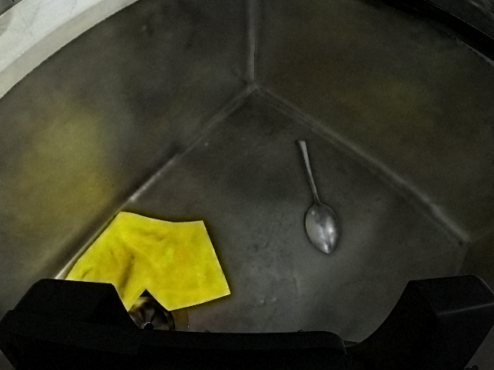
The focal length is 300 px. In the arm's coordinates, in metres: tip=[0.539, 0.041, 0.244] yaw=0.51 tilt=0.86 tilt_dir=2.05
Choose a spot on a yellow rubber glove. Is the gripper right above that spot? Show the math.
Yellow rubber glove: pixel (191, 277)
Spot straight below the gripper: (247, 335)
Gap right in the picture: about -0.062 m
Gap up in the picture: about 0.063 m
Picture right, in the arm's axes = (cos(yaw), sin(yaw)) = (cos(0.51), sin(0.51)) = (0.873, 0.488)
Picture up, in the arm's axes = (-sin(yaw), cos(yaw)) = (-0.488, 0.873)
Move = gap right * picture right + gap up * picture up = -0.062 * (0.873, 0.488) + 0.063 * (-0.488, 0.873) = (-0.085, 0.025) m
Goal = tip + move = (0.539, 0.041) + (-0.085, 0.025) = (0.454, 0.066) m
Distance to move = sqrt((-0.085)^2 + 0.025^2) = 0.089 m
Lined up (within 0.02 m)? 0.089 >= 0.02, so no
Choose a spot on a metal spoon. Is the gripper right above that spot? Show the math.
Metal spoon: pixel (318, 224)
Spot straight below the gripper: (247, 335)
Gap right in the picture: about 0.082 m
Gap up in the picture: about 0.122 m
Picture right, in the arm's axes = (cos(yaw), sin(yaw)) = (cos(0.51), sin(0.51)) = (0.873, 0.488)
Picture up, in the arm's axes = (-sin(yaw), cos(yaw)) = (-0.488, 0.873)
Move = gap right * picture right + gap up * picture up = 0.082 * (0.873, 0.488) + 0.122 * (-0.488, 0.873) = (0.012, 0.147) m
Goal = tip + move = (0.539, 0.041) + (0.012, 0.147) = (0.551, 0.188) m
Distance to move = sqrt(0.012^2 + 0.147^2) = 0.147 m
Lined up (within 0.02 m)? 0.147 >= 0.02, so no
